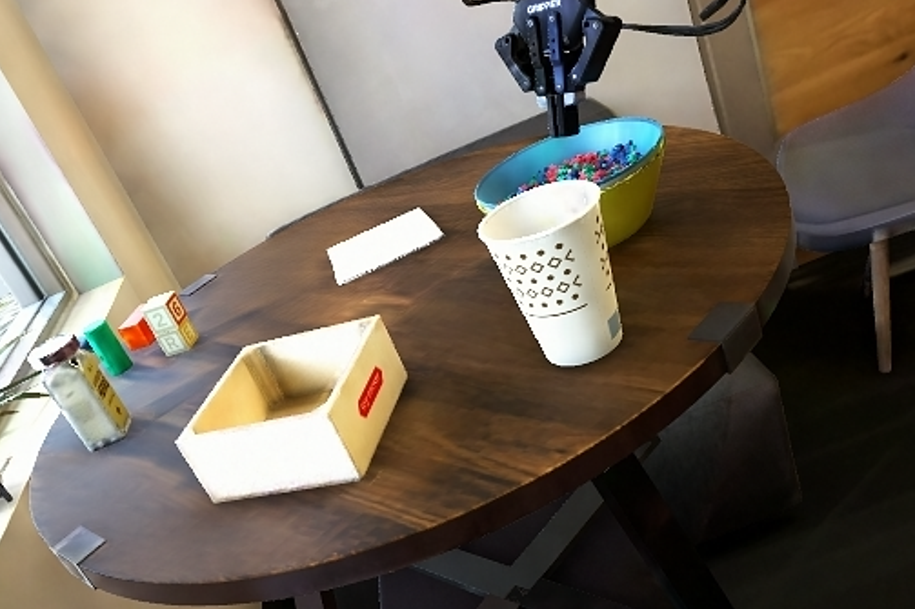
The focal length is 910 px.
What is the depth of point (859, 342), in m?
2.260
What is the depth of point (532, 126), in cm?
221.7
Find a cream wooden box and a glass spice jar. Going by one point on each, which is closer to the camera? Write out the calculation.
Cream wooden box: pixel (310, 408), depth ~ 75.7 cm
Glass spice jar: pixel (91, 397), depth ~ 84.4 cm
Comparison: 75.7 < 84.4
Closer to the camera: cream wooden box
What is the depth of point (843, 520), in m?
1.817
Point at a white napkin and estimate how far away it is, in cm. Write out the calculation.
Position in the image: (395, 233)
Edge pixels: (333, 268), (432, 222)
Apparent size = sqrt((432 - 333)**2 + (268 - 222)**2) = 109 px
True size ~ 12.3 cm
Distance = focal length * true size / apparent size = 910 * 12.3 / 109 = 102.7 cm
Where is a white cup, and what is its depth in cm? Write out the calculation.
Position in the image: (550, 268)
Edge pixels: (535, 187), (563, 365)
Apparent size = sqrt((563 - 535)**2 + (365 - 187)**2) = 180 px
True size ~ 13.3 cm
Distance = focal length * true size / apparent size = 910 * 13.3 / 180 = 67.2 cm
